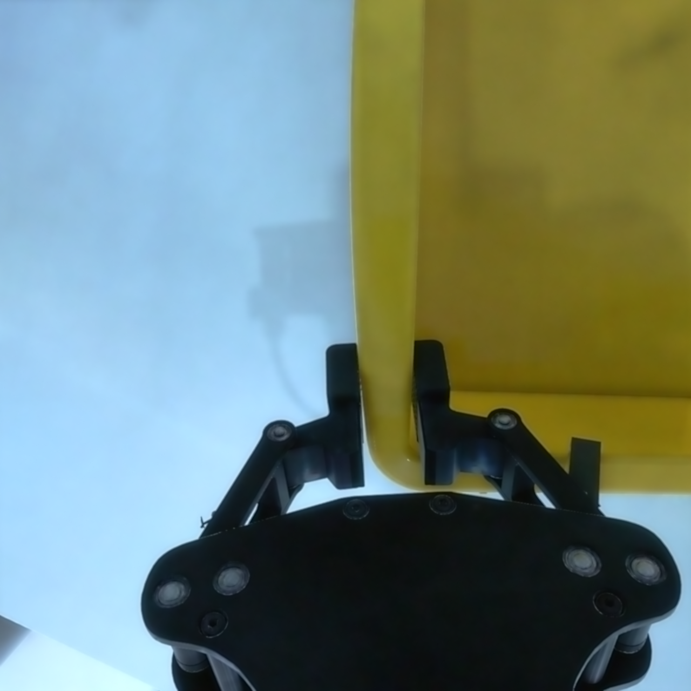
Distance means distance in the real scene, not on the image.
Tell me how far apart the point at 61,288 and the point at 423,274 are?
125 millimetres

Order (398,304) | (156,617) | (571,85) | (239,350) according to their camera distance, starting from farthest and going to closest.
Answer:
(239,350) > (571,85) > (398,304) > (156,617)

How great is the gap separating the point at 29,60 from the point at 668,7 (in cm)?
20.6

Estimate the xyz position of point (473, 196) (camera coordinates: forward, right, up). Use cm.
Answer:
(22.3, 4.2, 4.9)

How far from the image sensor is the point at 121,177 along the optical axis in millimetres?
233

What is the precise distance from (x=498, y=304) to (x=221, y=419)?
0.105 meters

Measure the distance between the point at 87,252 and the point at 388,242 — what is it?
0.418ft

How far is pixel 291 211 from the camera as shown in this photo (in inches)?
9.25

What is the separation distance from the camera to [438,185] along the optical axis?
22.2cm

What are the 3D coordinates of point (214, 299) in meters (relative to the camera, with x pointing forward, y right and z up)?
(0.240, -0.046, 0.016)

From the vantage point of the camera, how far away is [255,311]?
0.788 feet

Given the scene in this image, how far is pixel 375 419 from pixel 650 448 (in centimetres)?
6.9

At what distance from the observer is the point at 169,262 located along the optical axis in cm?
23.8

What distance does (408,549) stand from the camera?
12.0 cm

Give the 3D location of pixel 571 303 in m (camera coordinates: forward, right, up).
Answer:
(0.227, 0.075, 0.014)

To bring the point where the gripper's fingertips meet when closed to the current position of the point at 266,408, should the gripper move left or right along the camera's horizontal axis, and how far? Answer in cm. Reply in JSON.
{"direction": "left", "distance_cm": 3.8}

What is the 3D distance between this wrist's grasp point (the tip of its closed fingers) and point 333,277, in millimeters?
72

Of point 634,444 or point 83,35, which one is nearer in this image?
point 634,444

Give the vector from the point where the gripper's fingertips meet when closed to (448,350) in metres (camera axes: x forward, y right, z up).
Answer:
(0.055, 0.024, 0.005)

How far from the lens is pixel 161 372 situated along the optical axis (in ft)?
0.799

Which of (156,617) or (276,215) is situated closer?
(156,617)

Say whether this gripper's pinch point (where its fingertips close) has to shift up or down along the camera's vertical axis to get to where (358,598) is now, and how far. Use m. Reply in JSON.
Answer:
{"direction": "down", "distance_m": 0.035}

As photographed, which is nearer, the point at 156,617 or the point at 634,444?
the point at 156,617

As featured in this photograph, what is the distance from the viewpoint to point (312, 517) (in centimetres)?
12.7

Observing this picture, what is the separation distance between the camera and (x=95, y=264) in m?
0.238

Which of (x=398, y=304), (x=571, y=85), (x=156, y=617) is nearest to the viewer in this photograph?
(x=156, y=617)

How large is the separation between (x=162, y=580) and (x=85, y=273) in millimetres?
148
